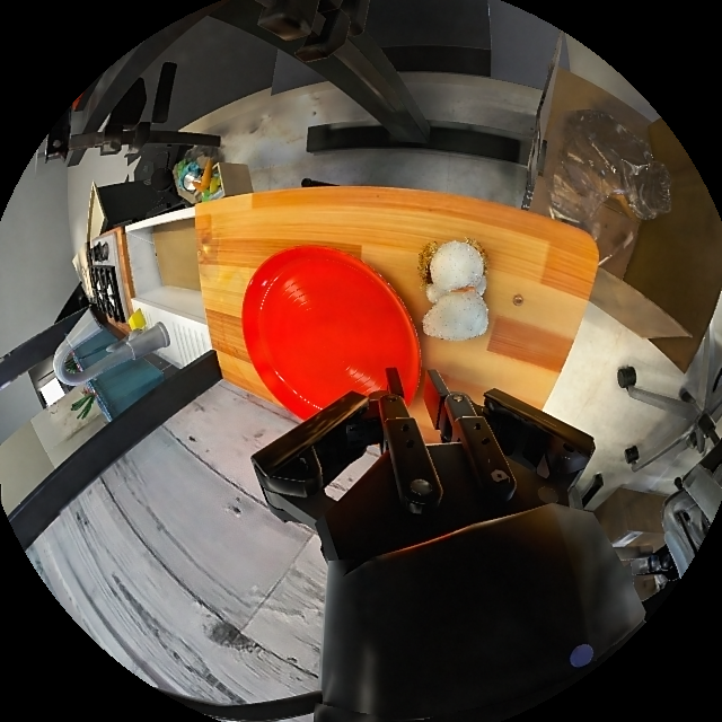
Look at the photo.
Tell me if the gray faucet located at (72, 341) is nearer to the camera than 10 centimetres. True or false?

False.

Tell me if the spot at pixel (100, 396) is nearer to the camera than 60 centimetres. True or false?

True.

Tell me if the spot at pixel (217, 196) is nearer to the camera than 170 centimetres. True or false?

True.

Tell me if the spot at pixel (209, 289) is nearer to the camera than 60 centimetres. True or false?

True.

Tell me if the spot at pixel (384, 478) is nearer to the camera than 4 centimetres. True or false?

False.

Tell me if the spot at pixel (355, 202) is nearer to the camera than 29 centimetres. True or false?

True.

